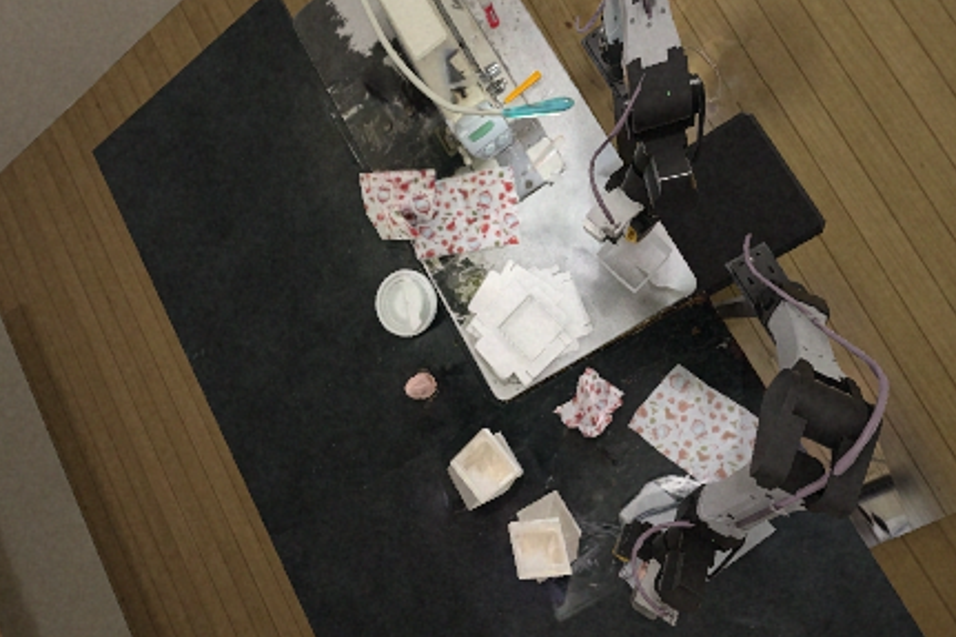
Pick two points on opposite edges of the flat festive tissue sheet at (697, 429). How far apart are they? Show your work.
True span: about 16.7 cm
Edges: (673, 461), (723, 395)
Apparent span = sqrt((723 - 673)^2 + (461 - 395)^2) = 83 px
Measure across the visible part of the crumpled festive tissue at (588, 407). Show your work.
True span: about 11.1 cm
Edges: (576, 425), (607, 382)
Apparent span = sqrt((607 - 576)^2 + (425 - 382)^2) = 53 px
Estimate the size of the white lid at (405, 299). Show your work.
True span: about 15.2 cm
Edges: (405, 271), (405, 337)
Apparent span = 337 - 271 = 66 px
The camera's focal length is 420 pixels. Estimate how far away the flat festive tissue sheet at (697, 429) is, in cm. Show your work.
Depth = focal length * true span / apparent span = 420 * 16.7 / 83 = 84.5 cm
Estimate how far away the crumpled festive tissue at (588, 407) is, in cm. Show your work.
Depth = focal length * true span / apparent span = 420 * 11.1 / 53 = 88.0 cm
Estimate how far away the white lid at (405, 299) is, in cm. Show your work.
Depth = focal length * true span / apparent span = 420 * 15.2 / 66 = 96.7 cm
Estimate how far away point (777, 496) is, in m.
0.44
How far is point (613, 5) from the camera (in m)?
0.62
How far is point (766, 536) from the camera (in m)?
0.81
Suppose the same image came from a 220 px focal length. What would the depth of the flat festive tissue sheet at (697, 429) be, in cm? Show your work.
Depth = focal length * true span / apparent span = 220 * 16.7 / 83 = 44.3 cm
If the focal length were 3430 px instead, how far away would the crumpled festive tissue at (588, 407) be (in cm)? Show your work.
Depth = focal length * true span / apparent span = 3430 * 11.1 / 53 = 718.4 cm
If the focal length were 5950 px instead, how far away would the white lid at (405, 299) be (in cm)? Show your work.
Depth = focal length * true span / apparent span = 5950 * 15.2 / 66 = 1370.3 cm
